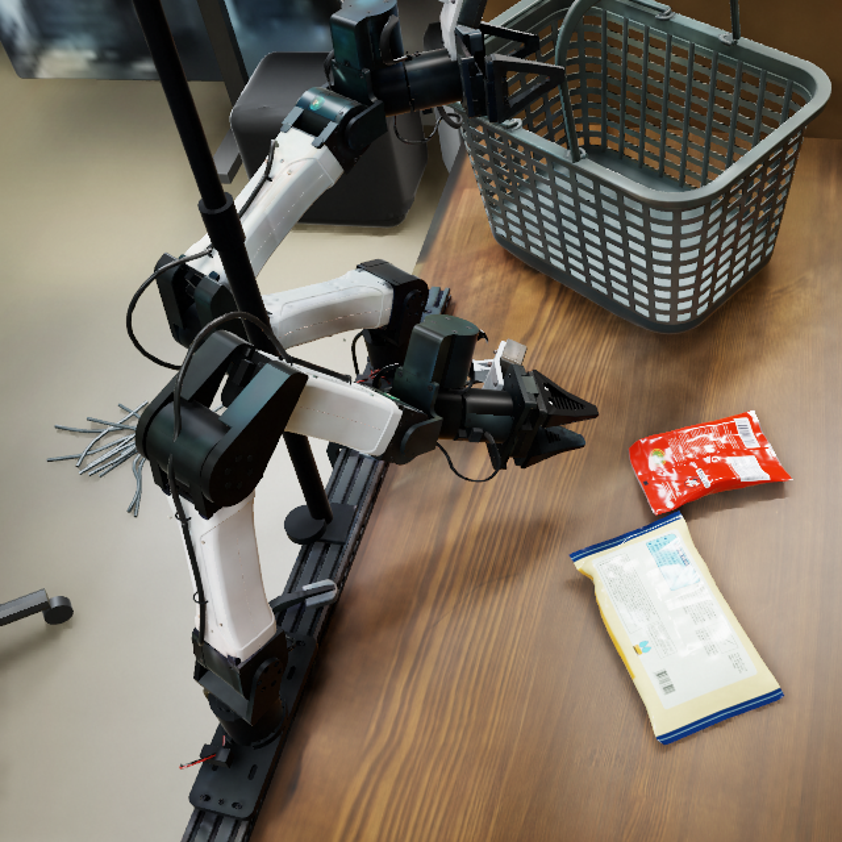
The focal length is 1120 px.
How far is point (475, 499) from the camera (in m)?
1.322
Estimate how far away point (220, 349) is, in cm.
92.0
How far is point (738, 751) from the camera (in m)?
1.081
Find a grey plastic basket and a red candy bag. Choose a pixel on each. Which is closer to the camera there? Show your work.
Grey plastic basket: at (659, 254), depth ~ 150.1 cm
Red candy bag: at (730, 451), depth ~ 127.8 cm
Comparison: 127.8 < 150.1
Closer: red candy bag
